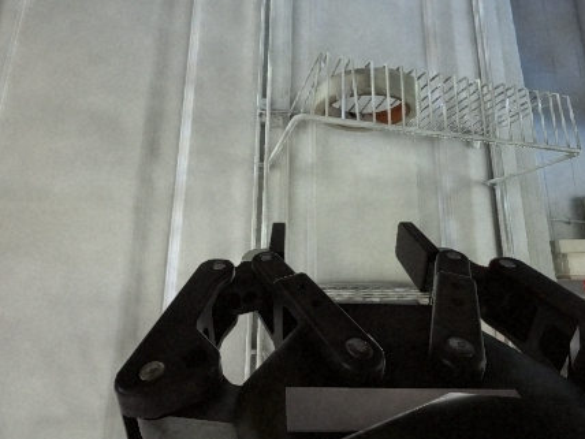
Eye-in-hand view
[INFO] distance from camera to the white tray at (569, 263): 17.2 inches
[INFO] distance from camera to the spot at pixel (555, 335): 4.0 inches
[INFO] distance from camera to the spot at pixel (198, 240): 12.0 inches
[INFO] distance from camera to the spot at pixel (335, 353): 2.9 inches
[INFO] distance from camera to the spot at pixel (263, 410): 2.6 inches
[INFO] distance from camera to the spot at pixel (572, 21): 34.0 inches
